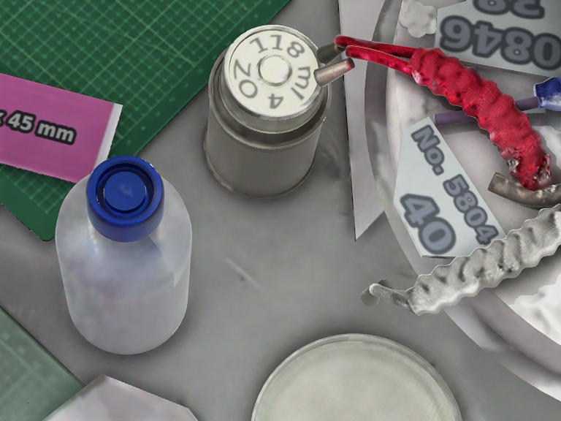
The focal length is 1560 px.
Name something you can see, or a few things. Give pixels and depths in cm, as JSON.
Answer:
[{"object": "red twisted cord", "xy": [535, 164], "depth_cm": 57.2}]

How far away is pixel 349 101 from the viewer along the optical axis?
2.488ft

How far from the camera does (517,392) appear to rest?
2.371 feet

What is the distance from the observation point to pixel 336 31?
775 millimetres

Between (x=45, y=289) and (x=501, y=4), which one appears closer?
(x=501, y=4)

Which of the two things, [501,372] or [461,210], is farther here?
[501,372]

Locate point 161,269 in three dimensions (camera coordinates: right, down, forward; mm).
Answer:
(-47, 23, 612)

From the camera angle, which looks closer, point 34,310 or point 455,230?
point 455,230

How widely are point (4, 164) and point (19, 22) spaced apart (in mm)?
74

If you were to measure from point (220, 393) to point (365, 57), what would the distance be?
193 millimetres

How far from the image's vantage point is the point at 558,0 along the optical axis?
603 mm

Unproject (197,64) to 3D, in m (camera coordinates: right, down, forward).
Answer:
(-0.040, -0.071, 0.760)

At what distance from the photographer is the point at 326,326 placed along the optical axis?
726mm

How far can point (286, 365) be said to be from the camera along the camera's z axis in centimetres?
71.6

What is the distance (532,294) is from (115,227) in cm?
15.5

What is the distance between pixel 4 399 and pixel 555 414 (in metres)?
0.25

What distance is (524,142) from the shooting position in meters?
0.57

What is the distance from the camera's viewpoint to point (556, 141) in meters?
0.59
